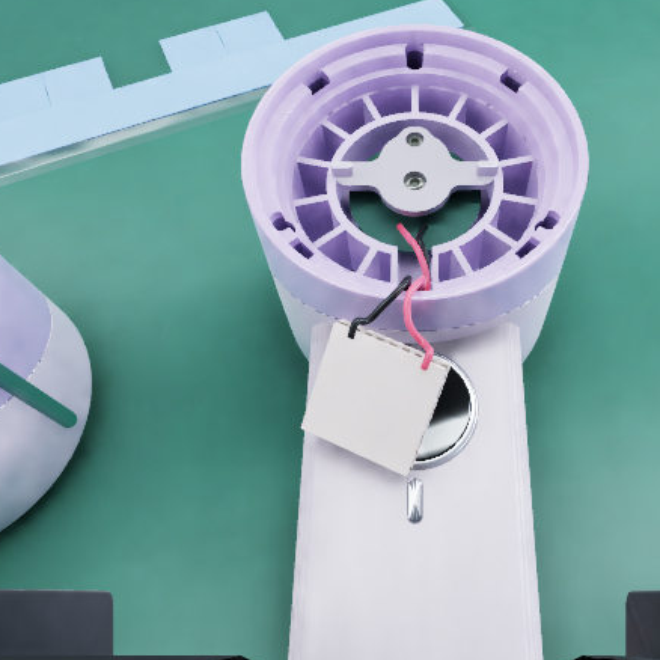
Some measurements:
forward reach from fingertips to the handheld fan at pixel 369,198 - 5.3 cm
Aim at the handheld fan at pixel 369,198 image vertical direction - Up
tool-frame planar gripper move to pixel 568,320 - Right 4.6 cm, up 4.2 cm
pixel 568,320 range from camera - 18.0 cm
